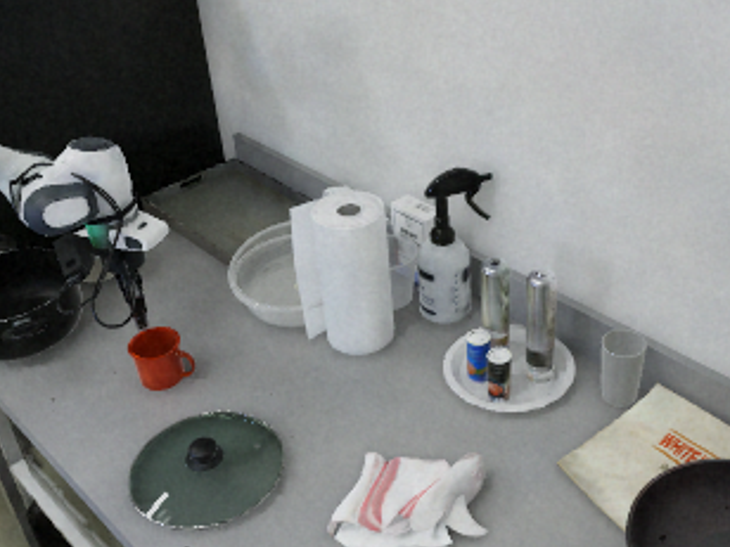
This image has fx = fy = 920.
[INFO] camera-to-red cup at [159, 342] distance: 1.7 m
[INFO] range to the point at [221, 460]: 1.5 m
[INFO] the glass lid at [219, 462] z distance from camera: 1.5 m
[INFO] further back: the silver grinder at [536, 280] or the spray bottle at [434, 290]: the spray bottle
[INFO] straight-line distance the black pot at [20, 297] to the drinking glass at [622, 342]: 1.2 m
[INFO] 3D dist the red cup at [159, 342] to the white towel at [387, 498]: 0.6 m
